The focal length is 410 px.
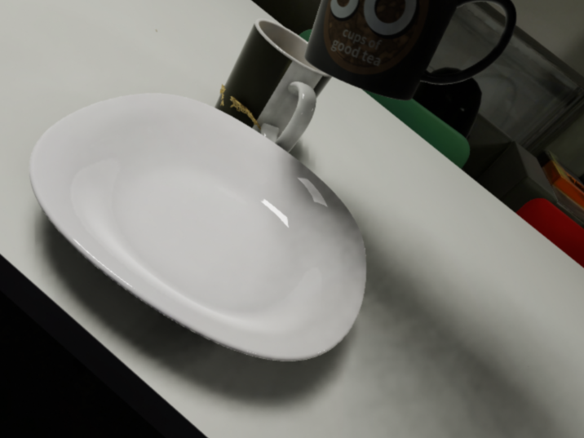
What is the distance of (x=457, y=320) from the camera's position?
0.393 meters

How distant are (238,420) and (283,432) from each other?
2.6 centimetres

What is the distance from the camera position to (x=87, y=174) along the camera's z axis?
9.08 inches

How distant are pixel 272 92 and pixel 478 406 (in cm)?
31.3

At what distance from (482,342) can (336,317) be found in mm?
224

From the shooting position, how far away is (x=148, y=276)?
19.6cm

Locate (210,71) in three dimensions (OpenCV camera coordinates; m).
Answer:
(-0.098, -0.176, 0.484)

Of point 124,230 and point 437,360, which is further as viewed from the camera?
point 437,360

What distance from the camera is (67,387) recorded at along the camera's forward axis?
850mm

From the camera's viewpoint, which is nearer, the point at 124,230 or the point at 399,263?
the point at 124,230

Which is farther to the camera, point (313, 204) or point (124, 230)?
point (313, 204)

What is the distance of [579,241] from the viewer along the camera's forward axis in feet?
3.159

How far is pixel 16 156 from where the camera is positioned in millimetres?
247

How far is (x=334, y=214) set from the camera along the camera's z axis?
13.16 inches

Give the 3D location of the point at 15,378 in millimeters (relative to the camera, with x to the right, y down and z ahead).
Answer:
(-544, 313, 814)

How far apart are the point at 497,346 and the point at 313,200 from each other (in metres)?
0.240

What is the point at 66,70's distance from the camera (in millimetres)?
332
